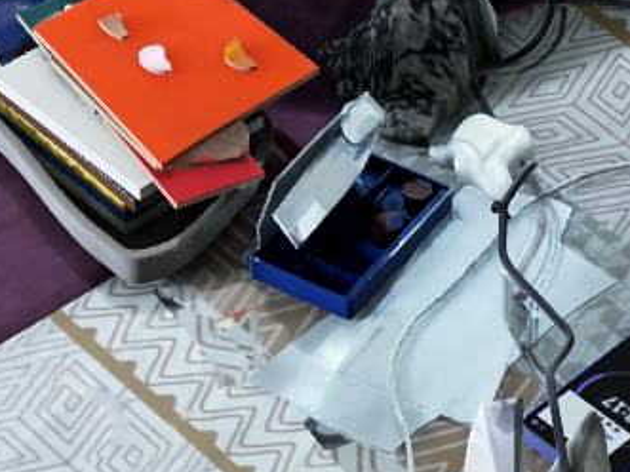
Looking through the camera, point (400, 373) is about 2.9 meters away.
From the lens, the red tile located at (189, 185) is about 2.9 meters away.
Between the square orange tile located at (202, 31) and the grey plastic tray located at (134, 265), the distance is 0.2 meters.
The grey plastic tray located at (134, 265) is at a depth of 2.9 meters.
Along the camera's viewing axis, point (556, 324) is 2.8 meters out.
